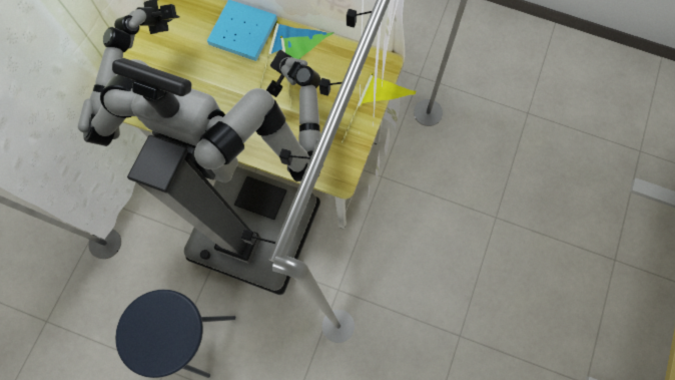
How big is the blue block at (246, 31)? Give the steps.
Physical size ≈ 20.4 cm
Endpoints: (217, 21), (267, 38)
Size in the image = √((267 − 217)² + (38 − 21)²) = 53 px
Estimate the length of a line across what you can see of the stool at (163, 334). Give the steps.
Physical size ≈ 32.3 cm
Endpoints: (120, 316), (198, 350)
Size in the image = √((198 − 120)² + (350 − 316)²) = 85 px
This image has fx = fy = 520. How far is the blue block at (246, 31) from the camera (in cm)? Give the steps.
Distance from the camera = focal length × physical size ÷ size in the image = 520 × 20.4 ÷ 53 = 200.2 cm
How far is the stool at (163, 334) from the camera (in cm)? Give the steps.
Distance from the camera = focal length × physical size ÷ size in the image = 520 × 32.3 ÷ 85 = 197.6 cm
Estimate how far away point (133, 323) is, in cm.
194.6
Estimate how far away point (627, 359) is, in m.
2.387
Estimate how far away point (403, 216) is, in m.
2.559
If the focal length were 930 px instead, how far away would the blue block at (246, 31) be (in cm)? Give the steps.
Distance from the camera = focal length × physical size ÷ size in the image = 930 × 20.4 ÷ 53 = 358.0 cm
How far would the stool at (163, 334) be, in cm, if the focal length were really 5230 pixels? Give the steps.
Distance from the camera = focal length × physical size ÷ size in the image = 5230 × 32.3 ÷ 85 = 1987.4 cm
